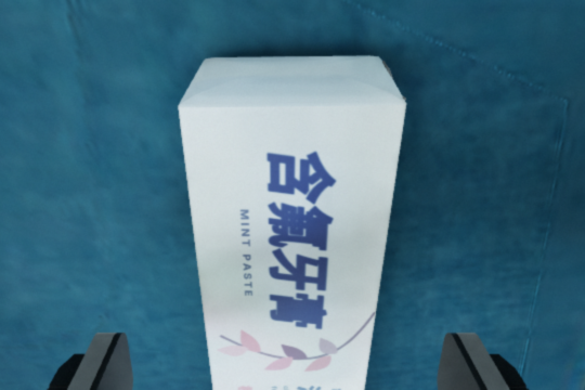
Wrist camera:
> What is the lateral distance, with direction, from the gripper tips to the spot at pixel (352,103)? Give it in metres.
0.016 m to the right
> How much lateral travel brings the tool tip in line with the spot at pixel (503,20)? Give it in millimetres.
66 mm to the right
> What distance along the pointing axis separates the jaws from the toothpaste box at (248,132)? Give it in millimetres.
7 mm
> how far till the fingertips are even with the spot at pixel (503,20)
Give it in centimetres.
4.5 cm
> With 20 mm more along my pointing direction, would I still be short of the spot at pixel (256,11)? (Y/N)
Y
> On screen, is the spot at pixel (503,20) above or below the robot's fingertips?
above
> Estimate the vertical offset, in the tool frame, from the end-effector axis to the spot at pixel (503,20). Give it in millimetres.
84 mm up
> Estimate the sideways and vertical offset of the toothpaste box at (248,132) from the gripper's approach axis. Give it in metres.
0.009 m to the left, 0.060 m up
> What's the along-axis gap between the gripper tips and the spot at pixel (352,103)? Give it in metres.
0.007 m
